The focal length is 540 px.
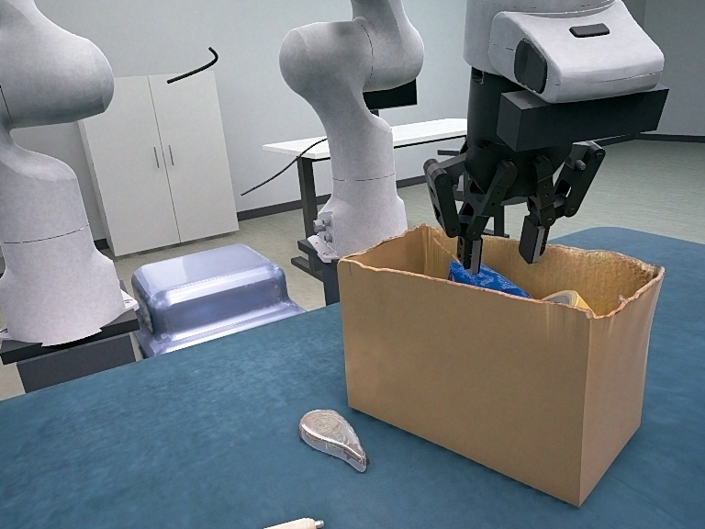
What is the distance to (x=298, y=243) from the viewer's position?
1.077 m

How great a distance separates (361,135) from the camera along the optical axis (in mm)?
875

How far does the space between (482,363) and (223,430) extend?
265 millimetres

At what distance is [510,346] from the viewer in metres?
0.388

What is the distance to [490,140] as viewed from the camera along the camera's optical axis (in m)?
0.367

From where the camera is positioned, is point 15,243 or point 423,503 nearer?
point 423,503

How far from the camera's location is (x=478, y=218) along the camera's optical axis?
414 mm

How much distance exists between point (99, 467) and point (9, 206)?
1.226 ft

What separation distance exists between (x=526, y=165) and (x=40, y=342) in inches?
25.80

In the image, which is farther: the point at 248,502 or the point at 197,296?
the point at 197,296

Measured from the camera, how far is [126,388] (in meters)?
0.618

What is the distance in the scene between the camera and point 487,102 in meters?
0.354

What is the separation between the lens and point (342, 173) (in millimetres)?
909

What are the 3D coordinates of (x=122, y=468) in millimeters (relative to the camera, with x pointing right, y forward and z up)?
(-205, 483, -182)

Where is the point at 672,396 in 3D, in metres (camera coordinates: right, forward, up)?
(0.304, 0.514, -0.125)

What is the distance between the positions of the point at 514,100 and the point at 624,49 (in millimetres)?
60

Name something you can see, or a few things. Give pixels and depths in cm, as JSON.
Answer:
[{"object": "cardboard box", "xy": [577, 403], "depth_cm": 36.6}]

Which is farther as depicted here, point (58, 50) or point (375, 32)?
point (375, 32)
